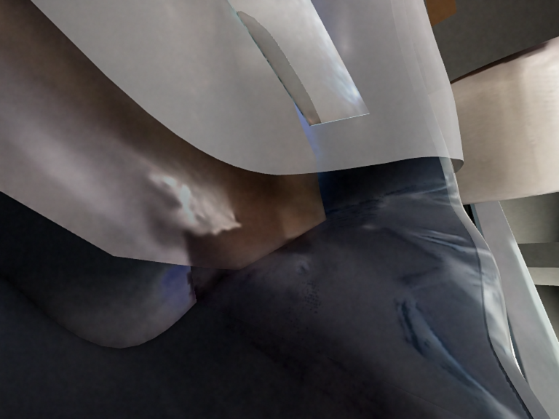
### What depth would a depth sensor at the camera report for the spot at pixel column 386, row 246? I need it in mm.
230 millimetres

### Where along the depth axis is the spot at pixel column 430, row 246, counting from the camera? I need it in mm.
212 millimetres

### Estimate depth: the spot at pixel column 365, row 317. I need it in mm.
187 millimetres

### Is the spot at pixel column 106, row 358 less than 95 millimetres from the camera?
nope

